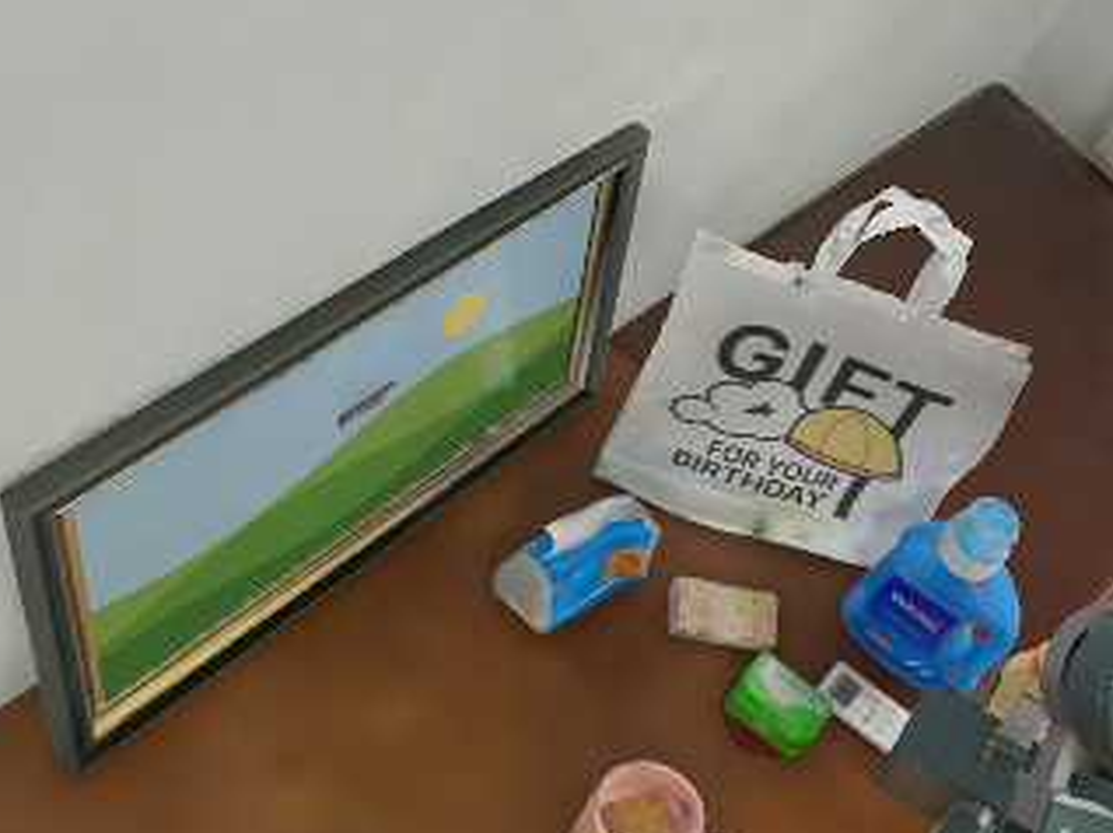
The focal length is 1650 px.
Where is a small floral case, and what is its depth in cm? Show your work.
Location: (698, 617)
Opposite edges: (669, 603), (776, 625)
Size in the image = √((776 - 669)² + (625 - 603)²) = 109 px
True size ≈ 10.9 cm
Distance from the camera = focal length · true size / size in the image = 1650 · 10.9 / 109 = 165.0 cm
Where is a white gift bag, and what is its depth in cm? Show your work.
Location: (775, 414)
Opposite edges: (672, 300), (993, 443)
Size in the image = √((993 - 672)² + (443 - 300)²) = 351 px
True size ≈ 33.1 cm
Distance from the camera = focal length · true size / size in the image = 1650 · 33.1 / 351 = 155.6 cm
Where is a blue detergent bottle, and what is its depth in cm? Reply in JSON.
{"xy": [922, 621], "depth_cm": 159.4}
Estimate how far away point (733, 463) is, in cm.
161.5
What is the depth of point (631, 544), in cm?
157.2
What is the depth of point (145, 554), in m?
1.249
